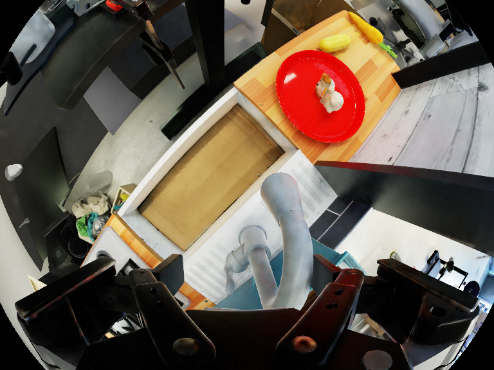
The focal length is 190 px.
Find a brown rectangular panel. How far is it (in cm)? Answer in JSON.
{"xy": [190, 194], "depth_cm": 38.9}
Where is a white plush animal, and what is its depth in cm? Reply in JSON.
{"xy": [333, 98], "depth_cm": 25.0}
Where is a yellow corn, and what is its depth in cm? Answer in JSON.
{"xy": [325, 46], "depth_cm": 26.9}
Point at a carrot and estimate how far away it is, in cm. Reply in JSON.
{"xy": [363, 28], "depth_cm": 27.3}
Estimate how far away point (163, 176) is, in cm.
37.0
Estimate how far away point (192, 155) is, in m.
0.377
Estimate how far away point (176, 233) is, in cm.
39.6
